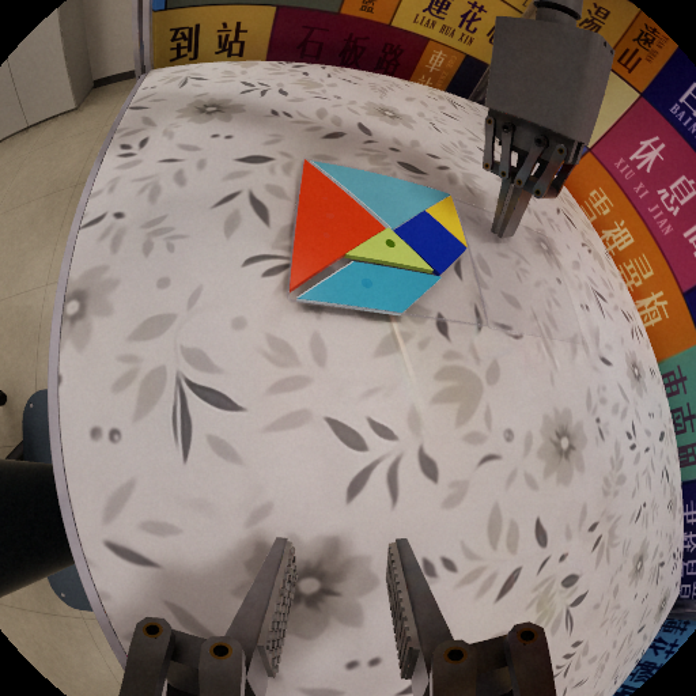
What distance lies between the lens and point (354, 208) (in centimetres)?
21.8

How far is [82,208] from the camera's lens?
0.18 meters

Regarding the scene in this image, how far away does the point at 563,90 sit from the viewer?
12.7cm

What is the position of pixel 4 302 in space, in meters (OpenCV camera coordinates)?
(-1.384, -0.184, 0.672)

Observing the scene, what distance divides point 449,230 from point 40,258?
1483mm

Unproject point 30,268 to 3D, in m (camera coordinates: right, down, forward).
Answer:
(-1.303, -0.327, 0.752)

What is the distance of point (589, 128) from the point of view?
14.2cm

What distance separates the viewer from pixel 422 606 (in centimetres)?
6.8

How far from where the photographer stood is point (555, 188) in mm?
204

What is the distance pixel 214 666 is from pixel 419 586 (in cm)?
6.7

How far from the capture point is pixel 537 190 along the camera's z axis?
0.20 meters

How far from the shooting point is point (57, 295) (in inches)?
6.21

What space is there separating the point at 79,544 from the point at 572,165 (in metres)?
0.45

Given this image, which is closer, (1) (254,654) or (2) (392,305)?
(1) (254,654)

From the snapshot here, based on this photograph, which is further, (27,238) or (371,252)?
(27,238)

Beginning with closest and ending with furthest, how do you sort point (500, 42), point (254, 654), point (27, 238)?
point (254, 654)
point (500, 42)
point (27, 238)

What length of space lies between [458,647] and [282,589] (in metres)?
0.06

